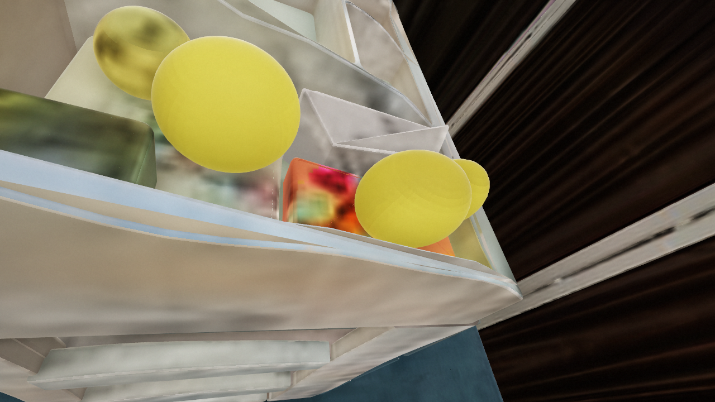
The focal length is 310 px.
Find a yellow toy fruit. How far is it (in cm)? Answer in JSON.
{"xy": [241, 106], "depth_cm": 6.3}
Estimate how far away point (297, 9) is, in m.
0.207
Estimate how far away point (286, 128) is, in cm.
7.3
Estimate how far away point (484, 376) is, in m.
0.305
